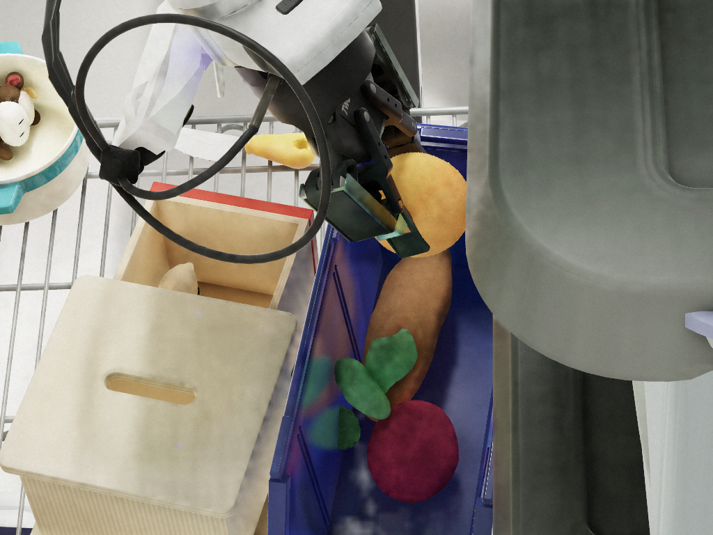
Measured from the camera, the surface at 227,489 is 1.15 m away.
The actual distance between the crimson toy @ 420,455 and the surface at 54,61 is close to 0.35 m.
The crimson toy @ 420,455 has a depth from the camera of 1.24 m.
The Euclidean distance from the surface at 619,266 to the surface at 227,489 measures 0.55 m.
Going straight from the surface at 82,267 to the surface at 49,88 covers 0.88 m.
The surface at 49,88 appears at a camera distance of 1.46 m.
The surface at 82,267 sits 2.33 m from the camera.
